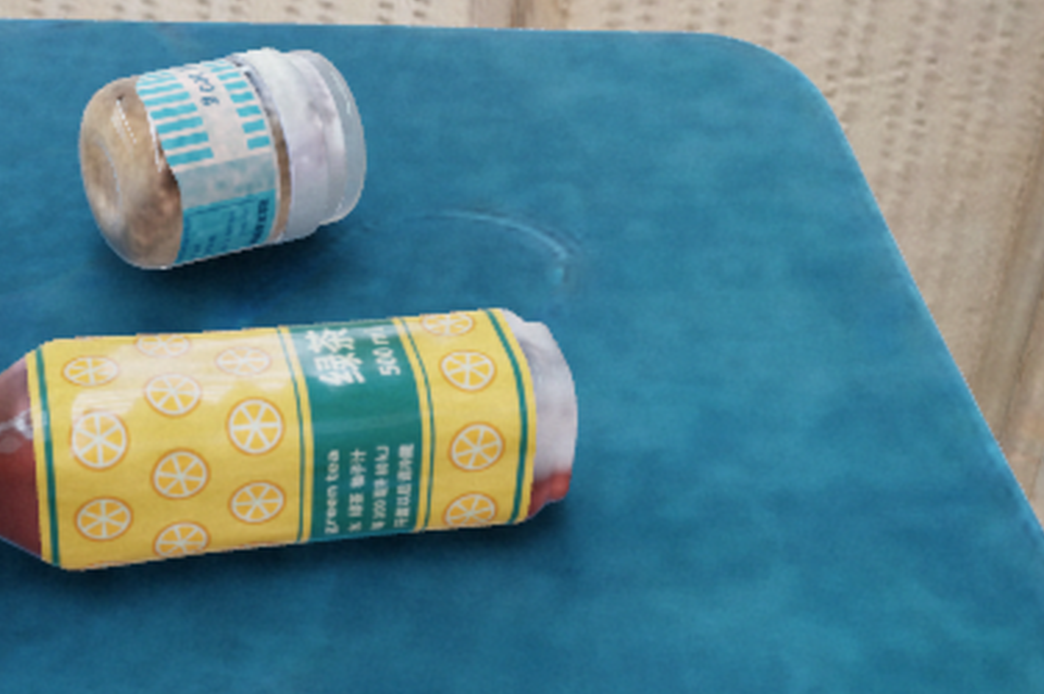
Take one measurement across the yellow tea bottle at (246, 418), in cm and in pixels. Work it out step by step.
True span ≈ 6.2 cm
Endpoints: (240, 330), (256, 546)
Apparent span = √((256 - 240)² + (546 - 330)²) = 217 px
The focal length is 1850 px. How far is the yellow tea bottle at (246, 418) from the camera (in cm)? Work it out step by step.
Depth = focal length · true span / apparent span = 1850 · 6.2 / 217 = 52.9 cm
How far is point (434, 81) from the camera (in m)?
0.820
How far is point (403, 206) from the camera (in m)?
0.722
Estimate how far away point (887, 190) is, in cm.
145.2
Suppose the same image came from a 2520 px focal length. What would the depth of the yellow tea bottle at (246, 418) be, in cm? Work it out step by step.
Depth = focal length · true span / apparent span = 2520 · 6.2 / 217 = 72.0 cm
